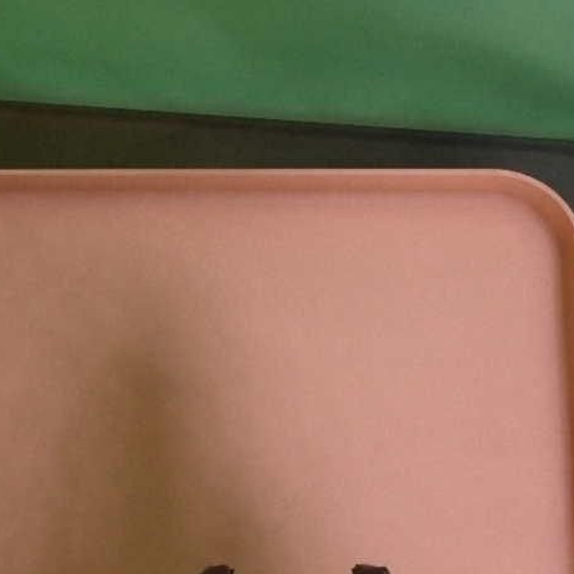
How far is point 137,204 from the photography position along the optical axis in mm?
230

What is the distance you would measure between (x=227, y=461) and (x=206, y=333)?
0.159ft

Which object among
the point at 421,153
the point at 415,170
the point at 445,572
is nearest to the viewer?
the point at 445,572

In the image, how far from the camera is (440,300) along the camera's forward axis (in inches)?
8.23

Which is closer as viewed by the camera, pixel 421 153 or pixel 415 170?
pixel 415 170

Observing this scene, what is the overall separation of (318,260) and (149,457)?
98 mm

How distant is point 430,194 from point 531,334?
6.5 centimetres

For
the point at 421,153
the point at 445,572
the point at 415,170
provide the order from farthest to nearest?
the point at 421,153, the point at 415,170, the point at 445,572

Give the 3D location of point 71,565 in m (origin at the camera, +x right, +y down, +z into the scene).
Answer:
(-0.078, 0.101, 0.196)

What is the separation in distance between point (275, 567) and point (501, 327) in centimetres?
11.8

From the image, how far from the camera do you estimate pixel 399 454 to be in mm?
197

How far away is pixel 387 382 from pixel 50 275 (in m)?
0.139

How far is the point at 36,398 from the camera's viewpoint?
0.213 metres

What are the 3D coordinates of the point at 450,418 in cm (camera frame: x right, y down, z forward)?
(5.9, 4.7, 19.8)

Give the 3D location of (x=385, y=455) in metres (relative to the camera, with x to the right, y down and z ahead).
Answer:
(0.035, 0.060, 0.197)

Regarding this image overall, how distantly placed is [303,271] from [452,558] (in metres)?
0.115

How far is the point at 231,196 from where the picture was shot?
0.226m

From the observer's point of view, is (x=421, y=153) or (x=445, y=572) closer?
(x=445, y=572)

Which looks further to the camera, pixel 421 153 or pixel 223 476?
pixel 421 153

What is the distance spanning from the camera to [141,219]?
22.8 centimetres

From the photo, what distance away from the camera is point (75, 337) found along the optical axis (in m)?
0.218

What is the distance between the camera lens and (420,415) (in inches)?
7.84

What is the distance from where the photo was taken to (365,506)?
19.3 cm
